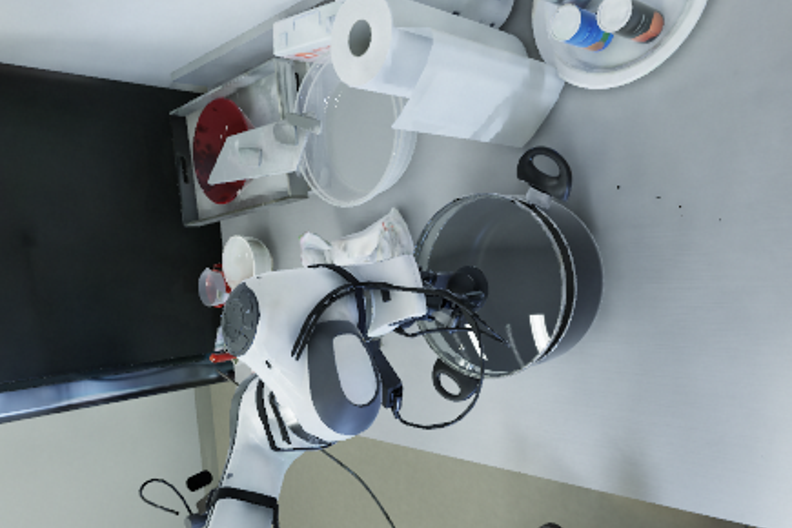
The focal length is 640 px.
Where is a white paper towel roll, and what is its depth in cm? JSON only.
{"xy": [463, 66], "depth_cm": 74.5}
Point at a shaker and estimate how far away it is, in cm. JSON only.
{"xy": [619, 17], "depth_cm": 73.2}
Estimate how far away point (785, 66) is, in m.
0.698
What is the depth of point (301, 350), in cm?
59.1
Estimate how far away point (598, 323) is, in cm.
89.4
